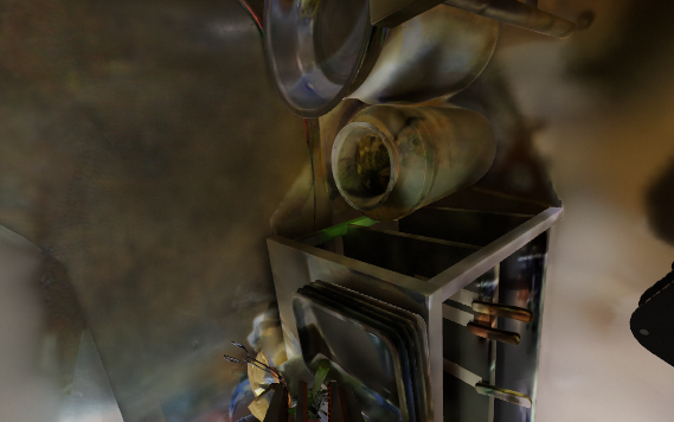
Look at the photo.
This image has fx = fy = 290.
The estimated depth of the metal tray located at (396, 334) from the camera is 18.0 in.
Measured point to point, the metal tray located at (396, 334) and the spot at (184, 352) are 30.0 in apart.
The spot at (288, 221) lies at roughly 42.2 in from the camera.
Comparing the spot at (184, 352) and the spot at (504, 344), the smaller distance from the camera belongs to the spot at (184, 352).
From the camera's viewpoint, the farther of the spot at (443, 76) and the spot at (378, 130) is the spot at (443, 76).
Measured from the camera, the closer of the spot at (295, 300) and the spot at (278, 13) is the spot at (295, 300).
